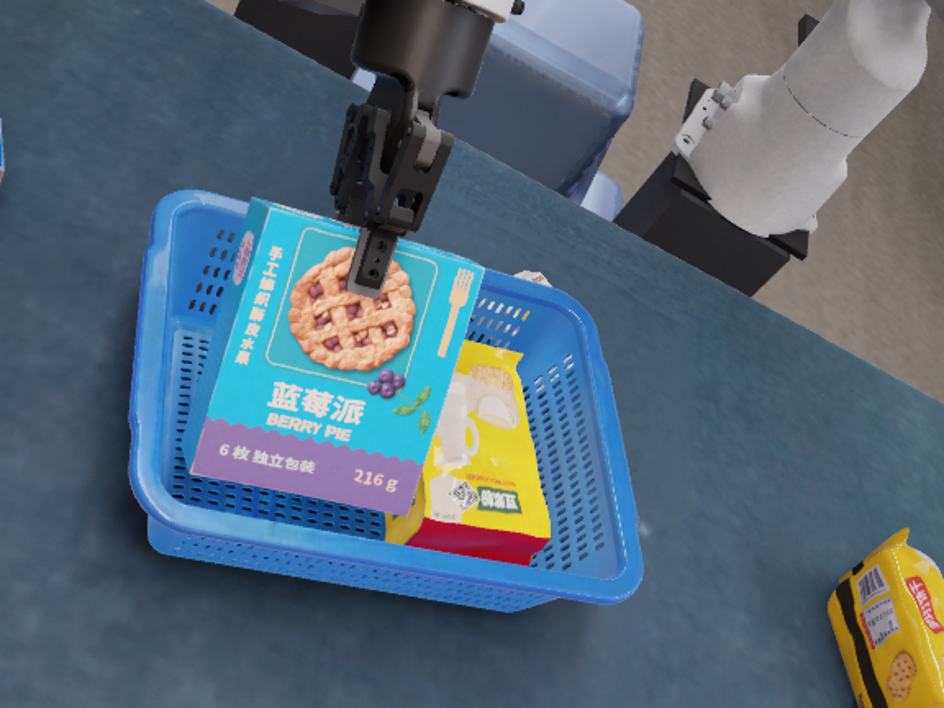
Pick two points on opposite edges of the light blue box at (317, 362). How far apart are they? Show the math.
True size ≈ 14.5 cm
Edges: (213, 332), (445, 399)
Apparent size = √((445 - 213)² + (399 - 332)²) = 241 px
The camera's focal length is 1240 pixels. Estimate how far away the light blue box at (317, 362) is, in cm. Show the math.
Depth = focal length × true size / apparent size = 1240 × 14.5 / 241 = 74.6 cm
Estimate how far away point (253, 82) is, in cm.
110.7
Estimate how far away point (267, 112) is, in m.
1.093
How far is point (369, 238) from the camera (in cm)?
70.4
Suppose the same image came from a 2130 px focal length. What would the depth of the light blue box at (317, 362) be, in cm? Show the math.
Depth = focal length × true size / apparent size = 2130 × 14.5 / 241 = 128.2 cm
